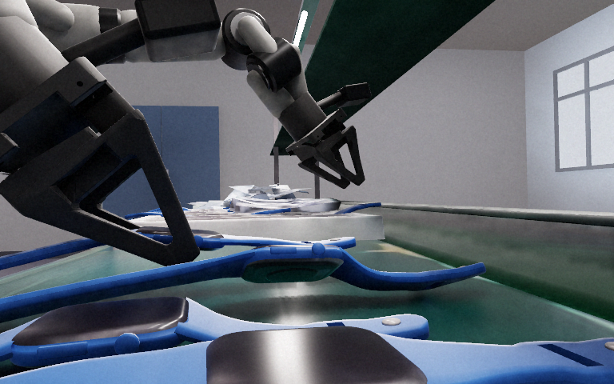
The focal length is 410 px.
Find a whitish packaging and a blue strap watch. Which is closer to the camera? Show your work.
Whitish packaging: pixel (330, 202), depth ≈ 66.0 cm
Blue strap watch: pixel (320, 263), depth ≈ 19.0 cm
Comparison: 19.0 < 66.0
Answer: blue strap watch
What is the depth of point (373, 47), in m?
1.105
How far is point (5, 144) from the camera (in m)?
0.166
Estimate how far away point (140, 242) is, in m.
0.203
